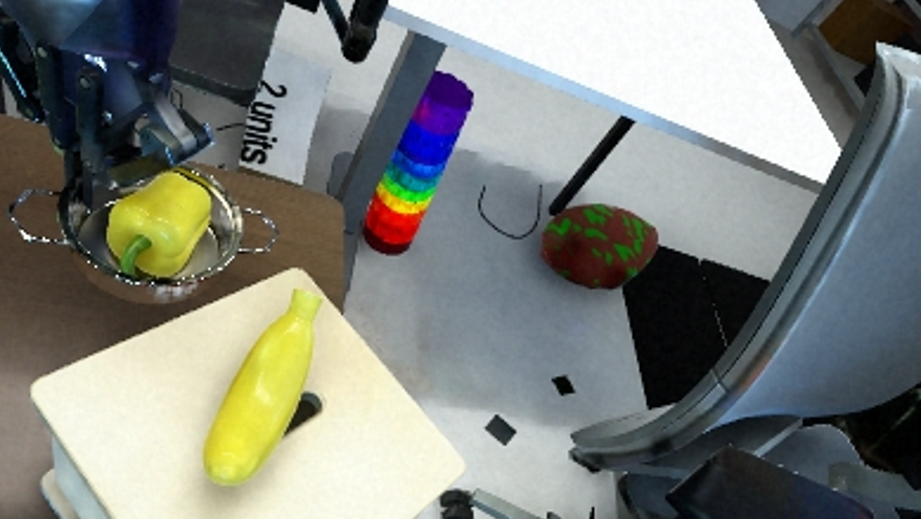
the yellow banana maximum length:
9.5 cm
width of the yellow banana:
3.1 cm
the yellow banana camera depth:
28.4 cm
